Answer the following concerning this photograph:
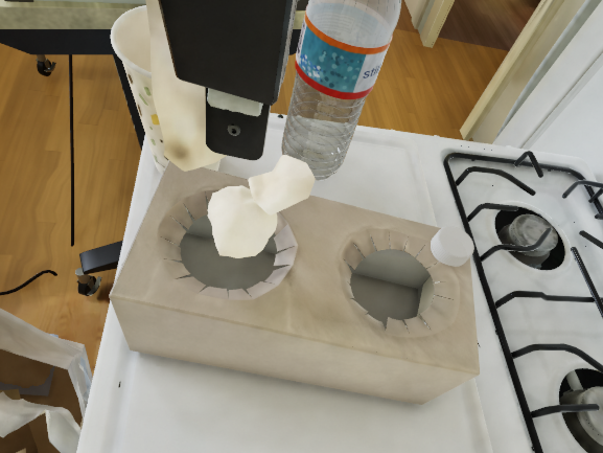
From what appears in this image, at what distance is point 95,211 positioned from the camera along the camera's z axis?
1.501 metres

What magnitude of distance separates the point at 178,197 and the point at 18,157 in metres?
1.643

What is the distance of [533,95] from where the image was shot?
31.43 inches

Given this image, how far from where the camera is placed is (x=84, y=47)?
0.768m

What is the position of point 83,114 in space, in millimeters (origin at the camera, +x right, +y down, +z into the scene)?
(-892, -430, 1798)

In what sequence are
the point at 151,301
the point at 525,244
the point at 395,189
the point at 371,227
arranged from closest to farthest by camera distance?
the point at 151,301 → the point at 371,227 → the point at 395,189 → the point at 525,244

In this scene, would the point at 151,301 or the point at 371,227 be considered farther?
the point at 371,227

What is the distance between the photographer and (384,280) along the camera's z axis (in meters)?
0.349

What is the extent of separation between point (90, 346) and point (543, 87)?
1294mm

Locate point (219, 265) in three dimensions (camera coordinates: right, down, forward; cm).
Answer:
(-6.5, 3.4, 32.6)

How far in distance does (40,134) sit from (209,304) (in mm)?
1779

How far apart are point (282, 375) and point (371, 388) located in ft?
0.210

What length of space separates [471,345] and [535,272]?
30.9cm

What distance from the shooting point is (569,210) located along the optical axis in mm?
581

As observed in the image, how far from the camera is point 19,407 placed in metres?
0.359

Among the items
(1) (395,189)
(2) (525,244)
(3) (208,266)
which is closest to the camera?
(3) (208,266)

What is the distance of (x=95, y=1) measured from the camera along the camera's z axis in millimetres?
723

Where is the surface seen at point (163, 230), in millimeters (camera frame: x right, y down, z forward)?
(-83, 6, 252)

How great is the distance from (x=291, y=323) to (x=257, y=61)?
15.6 centimetres

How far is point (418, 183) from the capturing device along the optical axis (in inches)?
17.60

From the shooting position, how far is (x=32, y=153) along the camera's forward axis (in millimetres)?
1613

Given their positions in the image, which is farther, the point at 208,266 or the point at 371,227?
the point at 208,266
